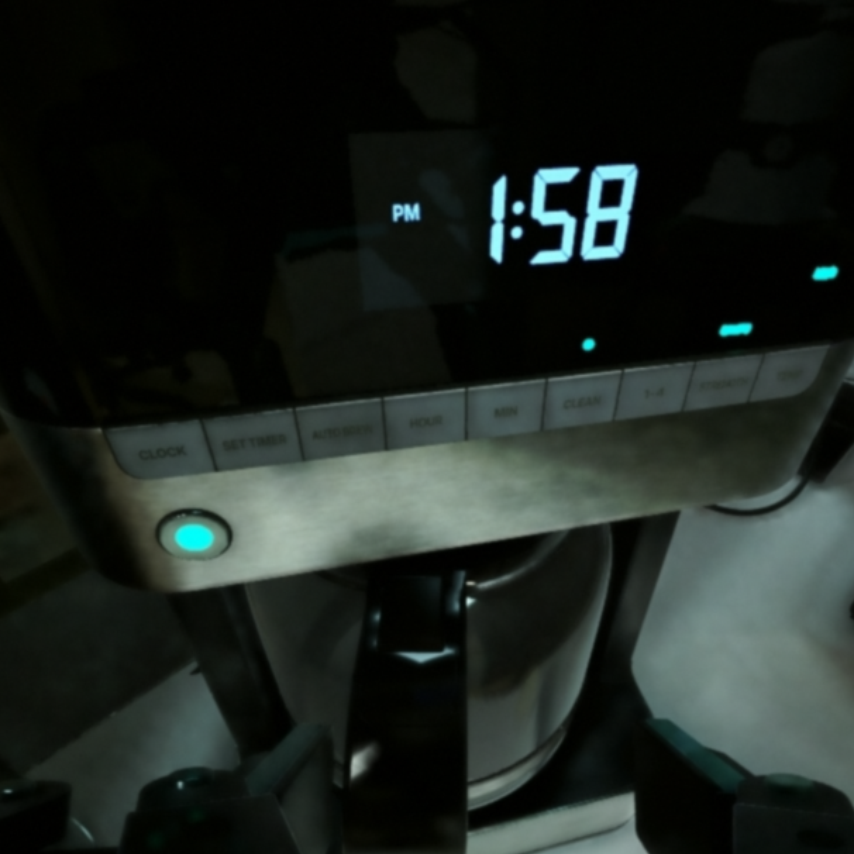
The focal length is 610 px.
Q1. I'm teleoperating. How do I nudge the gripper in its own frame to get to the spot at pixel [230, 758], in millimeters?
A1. 133mm left, then 58mm down, then 232mm forward

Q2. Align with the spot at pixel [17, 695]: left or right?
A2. left

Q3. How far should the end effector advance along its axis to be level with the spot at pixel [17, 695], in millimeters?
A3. 265mm

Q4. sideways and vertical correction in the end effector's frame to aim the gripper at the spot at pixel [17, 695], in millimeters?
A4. 279mm left, then 29mm down

